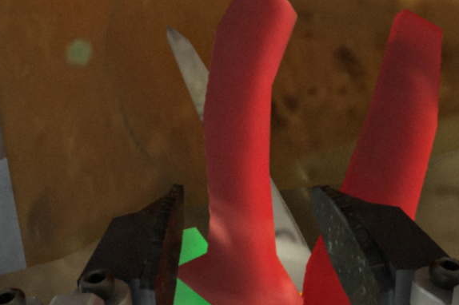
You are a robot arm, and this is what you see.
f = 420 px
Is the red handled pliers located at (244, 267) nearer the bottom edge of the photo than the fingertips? yes
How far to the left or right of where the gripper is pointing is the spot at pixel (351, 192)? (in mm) 39 mm right
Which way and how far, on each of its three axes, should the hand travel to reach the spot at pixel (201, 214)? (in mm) 16 mm left, 26 mm down, 42 mm forward
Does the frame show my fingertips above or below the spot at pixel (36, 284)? above
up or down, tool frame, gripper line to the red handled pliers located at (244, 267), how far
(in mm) 31 mm down
